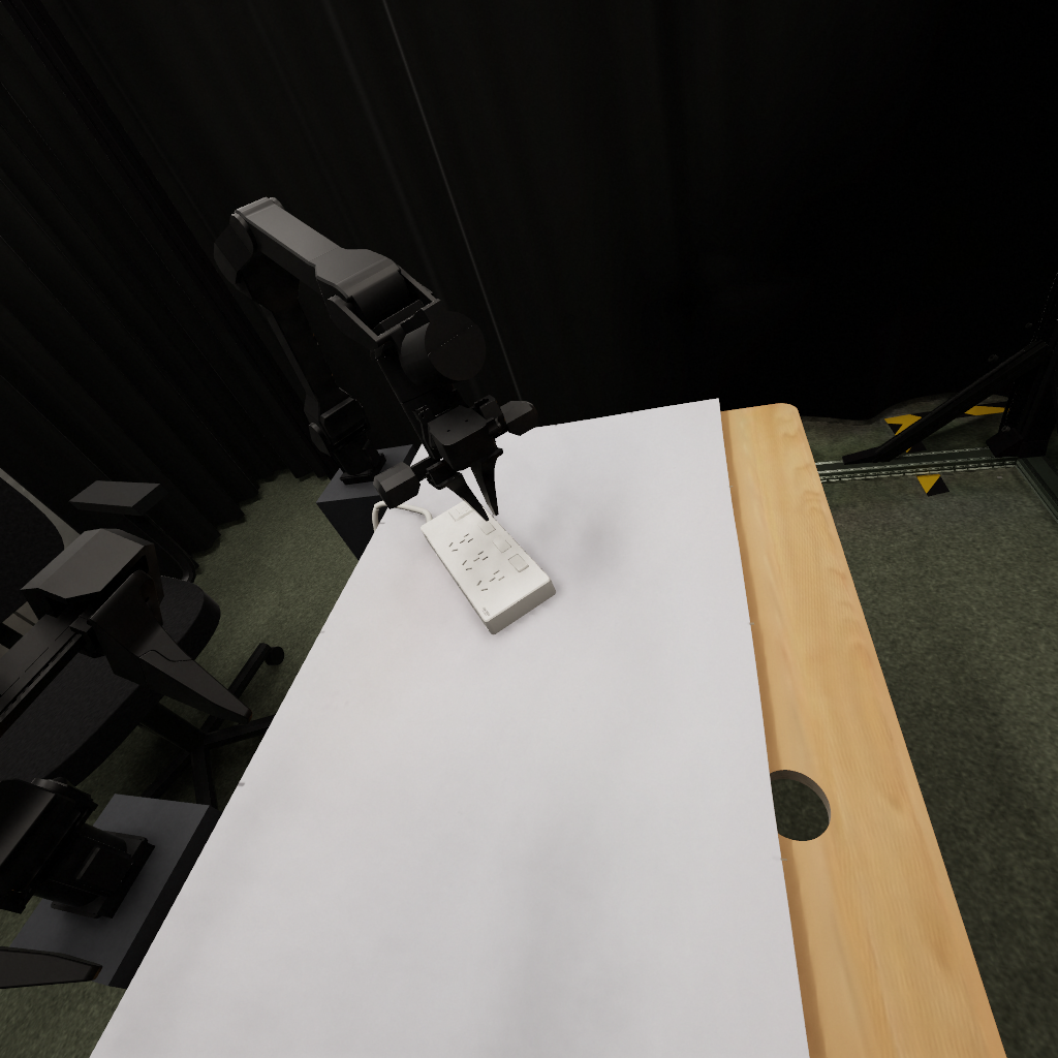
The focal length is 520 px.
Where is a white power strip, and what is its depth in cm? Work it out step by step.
Position in the image: (490, 559)
Opposite edges: (455, 582), (515, 541)
Span in the image = √((515 - 455)² + (582 - 541)²) = 73 px
Real span ≈ 8.8 cm
Depth = focal length · real span / span in the image = 520 · 8.8 / 73 = 62.7 cm
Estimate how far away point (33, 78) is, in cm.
142.8
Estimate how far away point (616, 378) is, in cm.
178.7
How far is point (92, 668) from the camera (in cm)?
104.5
